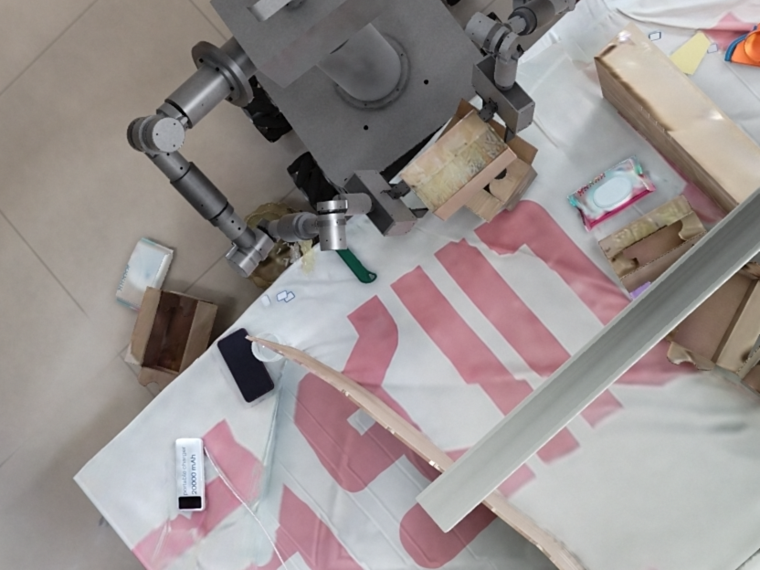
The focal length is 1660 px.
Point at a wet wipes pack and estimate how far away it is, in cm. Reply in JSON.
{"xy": [606, 187], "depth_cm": 369.2}
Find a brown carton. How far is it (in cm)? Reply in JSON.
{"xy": [439, 184], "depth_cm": 347.0}
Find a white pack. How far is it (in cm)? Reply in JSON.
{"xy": [153, 268], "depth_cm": 447.4}
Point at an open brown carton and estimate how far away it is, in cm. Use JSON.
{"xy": [170, 326], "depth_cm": 450.9}
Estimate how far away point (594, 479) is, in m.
3.708
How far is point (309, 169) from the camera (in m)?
4.281
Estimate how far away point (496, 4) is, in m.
4.392
